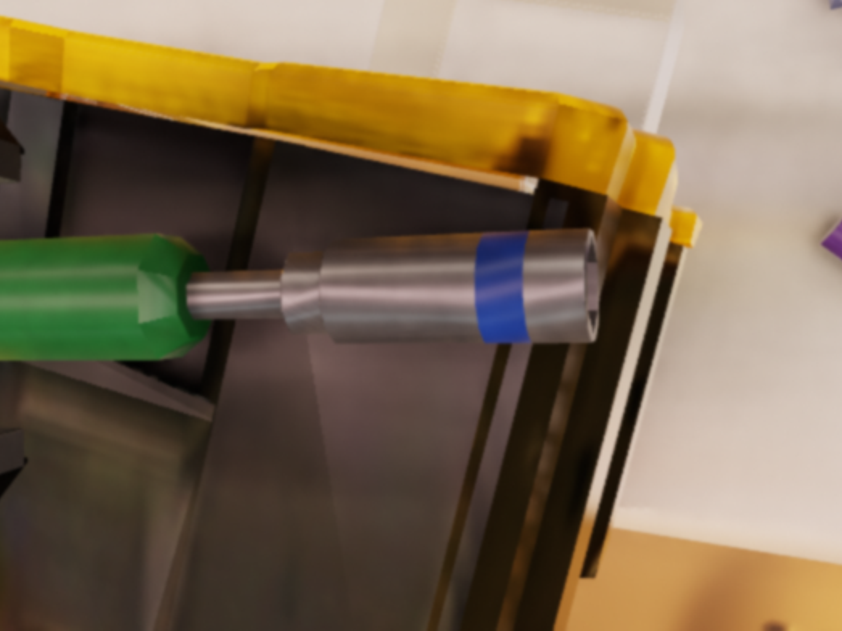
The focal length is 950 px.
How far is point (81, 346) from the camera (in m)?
0.181
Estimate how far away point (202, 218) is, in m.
0.213
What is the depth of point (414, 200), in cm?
18.2
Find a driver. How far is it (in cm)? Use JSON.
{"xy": [81, 314], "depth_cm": 17.6}
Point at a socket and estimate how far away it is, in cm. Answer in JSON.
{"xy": [503, 288], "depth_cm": 15.5}
